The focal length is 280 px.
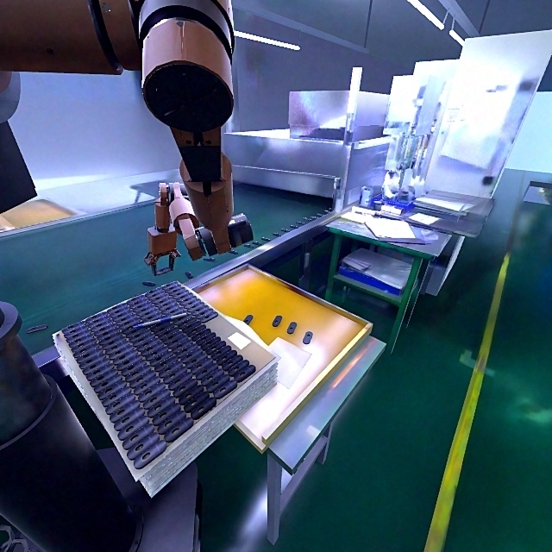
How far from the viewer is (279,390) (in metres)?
0.727

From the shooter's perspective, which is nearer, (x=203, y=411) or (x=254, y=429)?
(x=203, y=411)

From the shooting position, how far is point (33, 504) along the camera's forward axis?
480 millimetres

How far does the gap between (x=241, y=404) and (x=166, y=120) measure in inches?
22.98

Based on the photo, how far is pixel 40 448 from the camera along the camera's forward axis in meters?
0.453

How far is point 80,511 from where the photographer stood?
0.559m

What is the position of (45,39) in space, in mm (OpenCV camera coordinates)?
(-184, -188, 222)

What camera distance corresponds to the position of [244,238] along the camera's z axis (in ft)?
1.946

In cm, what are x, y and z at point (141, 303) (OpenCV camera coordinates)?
(-41.1, 8.3, 85.1)

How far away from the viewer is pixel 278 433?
2.081ft

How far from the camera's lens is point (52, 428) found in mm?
469

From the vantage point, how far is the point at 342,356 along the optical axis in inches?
31.44

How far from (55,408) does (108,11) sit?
1.839ft

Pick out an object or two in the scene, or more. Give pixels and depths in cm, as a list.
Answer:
- yellow tray [268, 300]: 106.4 cm
- cardboard sheet [254, 354]: 69.0 cm

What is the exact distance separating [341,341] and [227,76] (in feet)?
2.599

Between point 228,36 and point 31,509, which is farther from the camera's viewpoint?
point 31,509

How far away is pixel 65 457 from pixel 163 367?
21.9 cm

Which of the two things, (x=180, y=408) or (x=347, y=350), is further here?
(x=347, y=350)
